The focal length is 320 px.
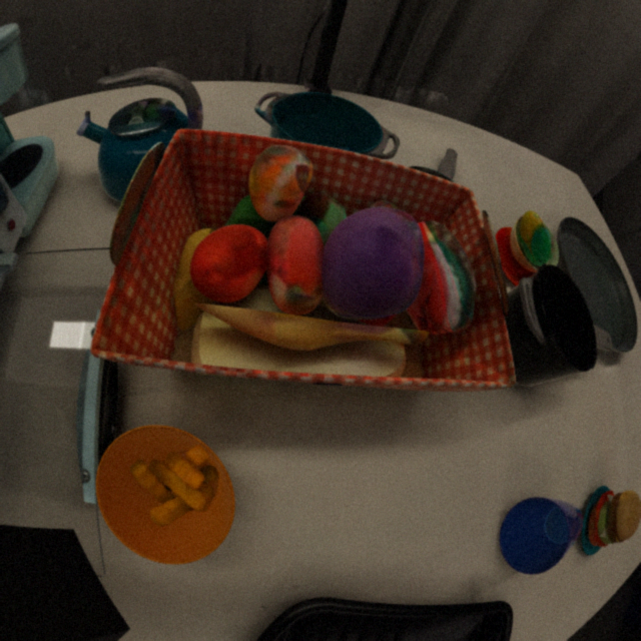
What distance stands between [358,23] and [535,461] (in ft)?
3.179

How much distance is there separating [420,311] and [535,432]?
0.216 meters

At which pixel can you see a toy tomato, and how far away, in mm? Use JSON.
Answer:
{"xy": [215, 265], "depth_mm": 192}

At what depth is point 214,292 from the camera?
20.1 centimetres

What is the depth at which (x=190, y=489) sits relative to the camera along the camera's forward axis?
0.558 feet

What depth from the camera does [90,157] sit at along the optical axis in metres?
0.292

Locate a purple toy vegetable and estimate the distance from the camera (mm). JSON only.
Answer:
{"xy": [378, 248], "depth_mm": 174}

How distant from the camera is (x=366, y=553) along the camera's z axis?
0.685 ft

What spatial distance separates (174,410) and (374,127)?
0.332 metres

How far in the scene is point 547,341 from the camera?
0.743 ft

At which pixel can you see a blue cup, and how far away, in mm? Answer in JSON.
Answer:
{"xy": [544, 532], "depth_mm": 236}

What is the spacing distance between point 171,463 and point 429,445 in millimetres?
210

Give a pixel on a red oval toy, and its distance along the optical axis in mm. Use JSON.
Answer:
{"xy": [286, 277], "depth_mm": 200}

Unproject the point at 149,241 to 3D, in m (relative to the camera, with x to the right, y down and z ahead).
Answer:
(-0.112, -0.051, 0.183)

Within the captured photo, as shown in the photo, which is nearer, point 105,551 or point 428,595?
point 105,551

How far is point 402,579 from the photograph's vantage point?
0.203 meters

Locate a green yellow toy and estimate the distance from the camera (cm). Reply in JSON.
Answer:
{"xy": [538, 236], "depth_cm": 32.0}

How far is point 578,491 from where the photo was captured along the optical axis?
10.53 inches

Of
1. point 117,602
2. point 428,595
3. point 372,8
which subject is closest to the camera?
point 117,602

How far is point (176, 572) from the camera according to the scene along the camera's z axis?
0.172 metres

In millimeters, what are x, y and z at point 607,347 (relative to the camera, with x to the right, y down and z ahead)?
(345, 32, 272)

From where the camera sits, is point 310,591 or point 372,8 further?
point 372,8

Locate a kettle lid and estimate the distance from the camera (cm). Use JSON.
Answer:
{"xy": [150, 110], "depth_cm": 23.1}
